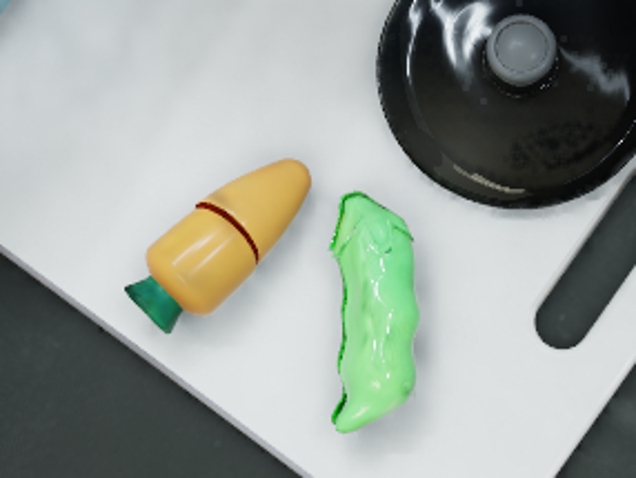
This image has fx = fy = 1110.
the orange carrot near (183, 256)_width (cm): 5
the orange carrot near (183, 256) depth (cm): 41
